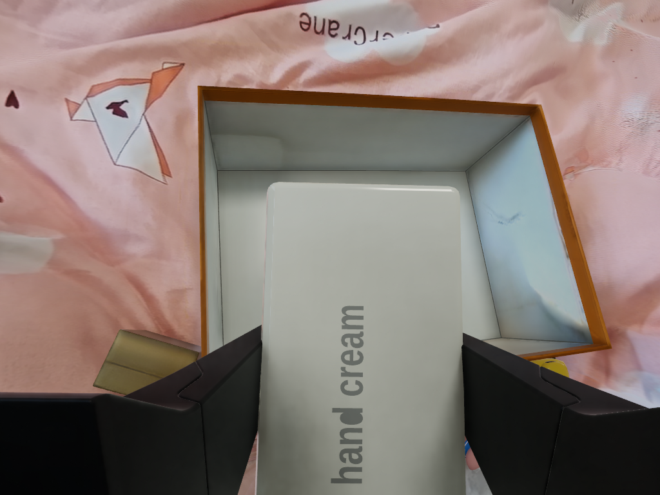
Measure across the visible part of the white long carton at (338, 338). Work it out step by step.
Actual span: about 5.4 cm
Endpoints: (261, 338), (462, 338)
Span in pixels = 462 - 261 = 201 px
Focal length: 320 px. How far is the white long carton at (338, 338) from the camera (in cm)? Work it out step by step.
Depth = focal length * actual span / span in pixels = 320 * 5.4 / 201 = 8.6 cm
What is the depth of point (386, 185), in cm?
9.1
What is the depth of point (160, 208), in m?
0.303
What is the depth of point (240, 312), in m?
0.298
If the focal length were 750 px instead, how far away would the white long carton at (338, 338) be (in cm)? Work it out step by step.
Depth = focal length * actual span / span in pixels = 750 * 5.4 / 201 = 20.1 cm
